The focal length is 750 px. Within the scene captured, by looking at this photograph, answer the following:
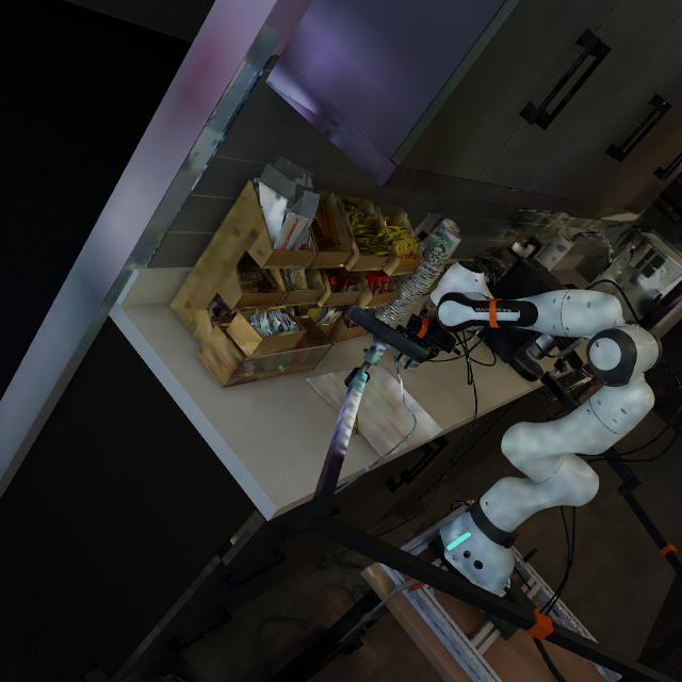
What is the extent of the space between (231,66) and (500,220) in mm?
1920

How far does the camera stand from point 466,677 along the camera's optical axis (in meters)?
1.68

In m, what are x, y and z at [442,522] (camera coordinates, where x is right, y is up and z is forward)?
(0.271, -0.483, 2.001)

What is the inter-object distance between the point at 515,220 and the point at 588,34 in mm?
1839

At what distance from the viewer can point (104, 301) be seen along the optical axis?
1.69m

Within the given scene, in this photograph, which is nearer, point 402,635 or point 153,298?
point 153,298

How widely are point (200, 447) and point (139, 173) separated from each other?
1.956 ft

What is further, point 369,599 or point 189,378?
point 369,599

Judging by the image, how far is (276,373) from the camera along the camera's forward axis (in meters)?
1.85

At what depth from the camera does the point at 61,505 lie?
1903 mm

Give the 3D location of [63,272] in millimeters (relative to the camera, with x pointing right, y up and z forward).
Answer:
(-1166, 289, 3159)

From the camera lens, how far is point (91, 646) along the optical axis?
1.90m

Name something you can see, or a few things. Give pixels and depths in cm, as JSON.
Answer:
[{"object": "white packet", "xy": [289, 227], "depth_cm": 164.0}, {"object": "wooden box", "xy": [275, 363], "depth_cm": 180.5}]

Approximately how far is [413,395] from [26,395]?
1.06 m

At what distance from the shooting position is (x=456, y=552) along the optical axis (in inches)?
73.47

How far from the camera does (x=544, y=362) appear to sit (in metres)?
3.14

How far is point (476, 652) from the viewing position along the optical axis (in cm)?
169.7

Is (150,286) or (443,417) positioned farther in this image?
(443,417)
